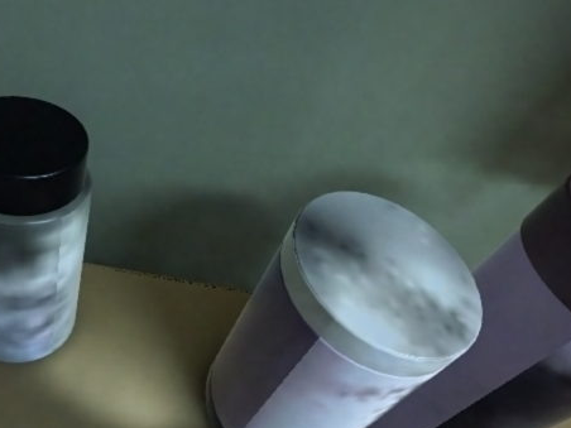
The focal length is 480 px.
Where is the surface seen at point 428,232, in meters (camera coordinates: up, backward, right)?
(-0.009, -0.219, 0.064)

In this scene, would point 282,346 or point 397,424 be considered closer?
point 282,346

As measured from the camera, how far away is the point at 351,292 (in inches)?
6.93

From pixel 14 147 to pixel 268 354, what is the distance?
12.7 cm

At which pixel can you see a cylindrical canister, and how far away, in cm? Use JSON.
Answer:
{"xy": [335, 287], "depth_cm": 17.5}

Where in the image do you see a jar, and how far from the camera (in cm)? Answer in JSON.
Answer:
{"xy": [15, 179], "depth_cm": 15.7}

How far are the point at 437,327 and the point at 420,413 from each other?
0.312 ft

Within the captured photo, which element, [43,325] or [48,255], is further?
[43,325]

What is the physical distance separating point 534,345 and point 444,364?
49mm

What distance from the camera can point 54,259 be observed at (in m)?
0.192

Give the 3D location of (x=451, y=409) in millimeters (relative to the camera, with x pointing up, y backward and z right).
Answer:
(-94, -238, 80)

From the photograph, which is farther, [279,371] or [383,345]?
[279,371]

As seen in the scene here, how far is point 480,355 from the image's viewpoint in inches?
8.64

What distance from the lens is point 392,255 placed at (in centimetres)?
19.9

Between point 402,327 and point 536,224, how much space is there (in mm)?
77

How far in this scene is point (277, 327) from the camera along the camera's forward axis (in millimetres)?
191

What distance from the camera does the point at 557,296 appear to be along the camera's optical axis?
189 mm

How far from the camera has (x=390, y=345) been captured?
16.6cm

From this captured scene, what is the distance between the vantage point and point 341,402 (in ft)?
0.624
